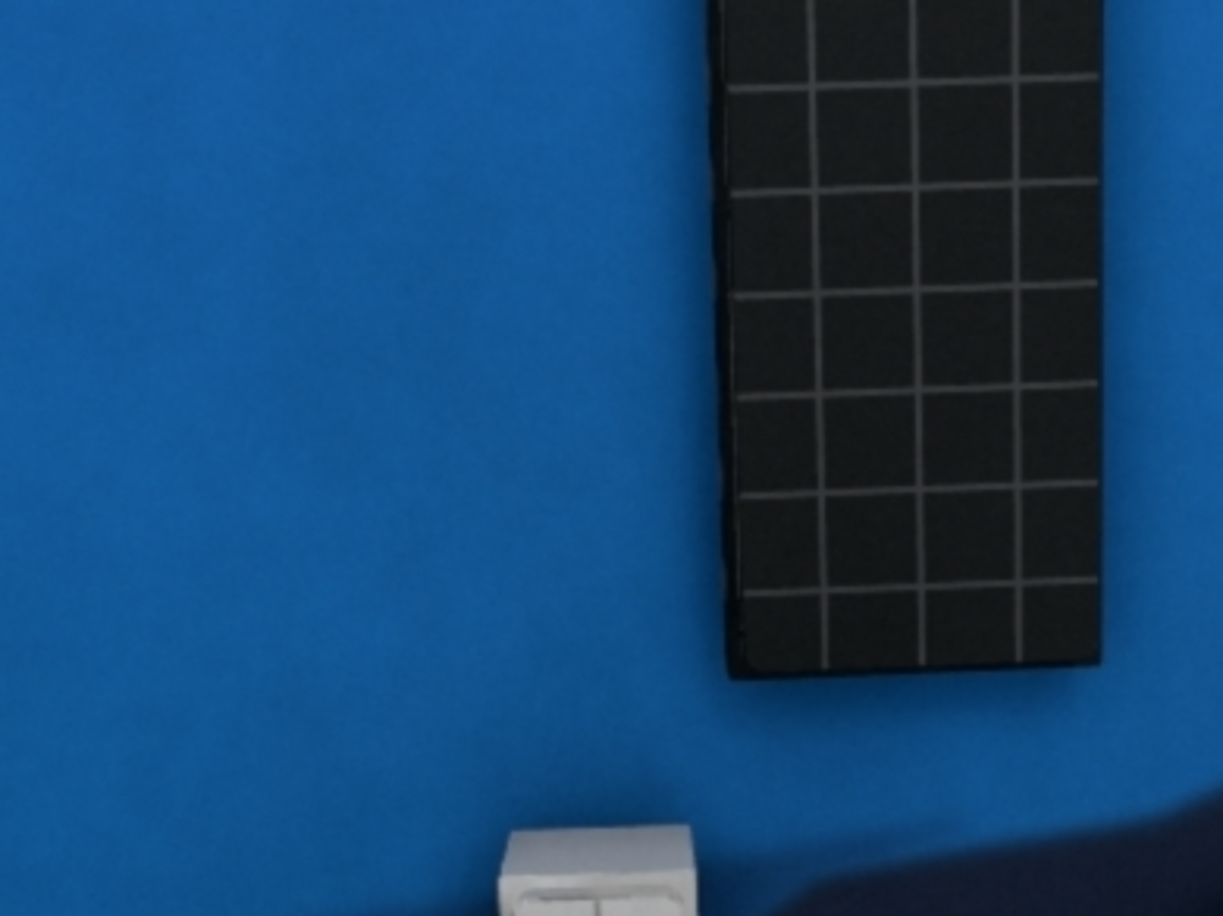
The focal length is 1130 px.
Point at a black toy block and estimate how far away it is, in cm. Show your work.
Pixel: (904, 472)
Edges: (712, 285), (1103, 273)
Size in pixels = sqrt((1103 - 712)^2 + (285 - 273)^2) = 391 px
Physical size: about 3.1 cm
Depth = focal length * physical size / size in pixels = 1130 * 3.1 / 391 = 9.0 cm
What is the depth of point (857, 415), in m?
0.091
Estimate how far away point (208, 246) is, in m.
0.094
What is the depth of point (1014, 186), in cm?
8.9
